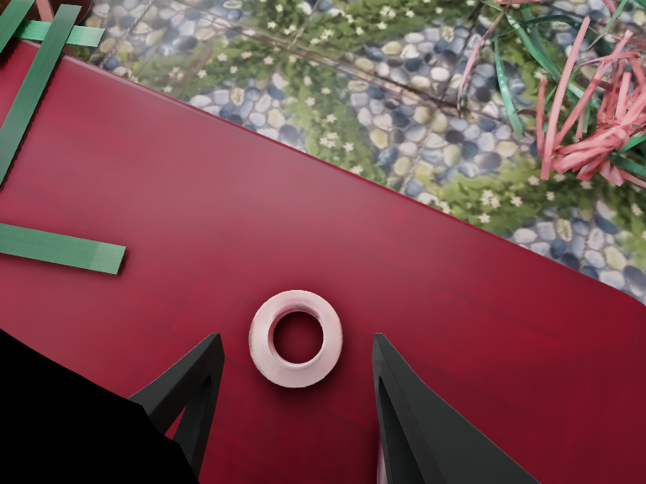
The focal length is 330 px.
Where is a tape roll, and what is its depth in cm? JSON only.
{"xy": [320, 365], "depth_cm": 15.0}
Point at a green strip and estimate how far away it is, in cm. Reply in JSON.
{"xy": [100, 256], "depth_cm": 17.8}
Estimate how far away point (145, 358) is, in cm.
16.8
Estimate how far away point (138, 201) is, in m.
0.192
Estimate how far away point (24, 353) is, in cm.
1.3
